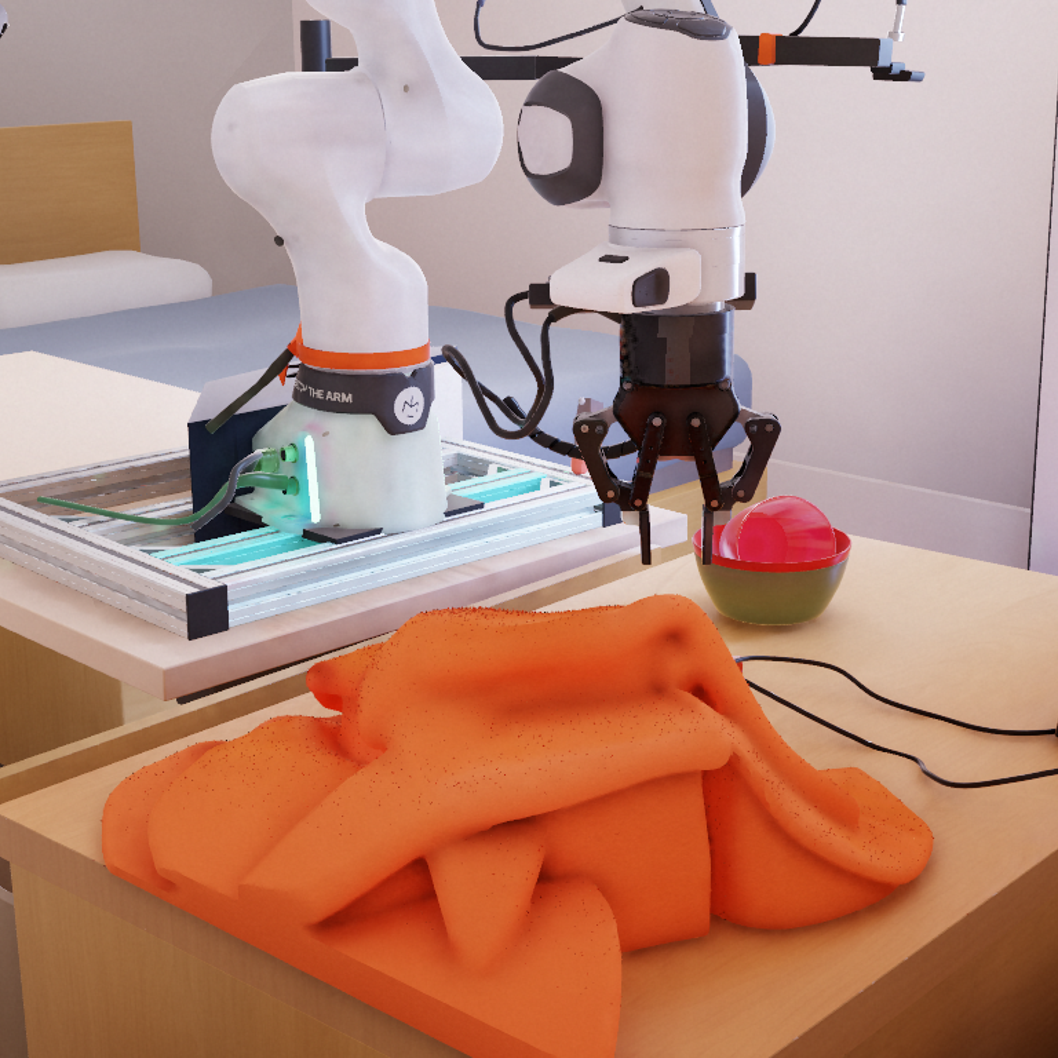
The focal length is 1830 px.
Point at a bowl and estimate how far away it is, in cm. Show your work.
Location: (809, 594)
Edges: (705, 588), (837, 589)
Size in the image = sqrt((837 - 705)^2 + (589 - 588)^2) = 132 px
Physical size ≈ 9.7 cm
Depth = focal length * physical size / size in the image = 1830 * 9.7 / 132 = 134.5 cm
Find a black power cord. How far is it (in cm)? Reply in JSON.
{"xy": [796, 708], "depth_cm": 113.6}
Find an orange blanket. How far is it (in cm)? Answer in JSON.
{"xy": [416, 820], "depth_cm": 83.9}
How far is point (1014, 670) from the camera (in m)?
1.252
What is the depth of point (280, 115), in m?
1.473
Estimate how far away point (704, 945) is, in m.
0.889
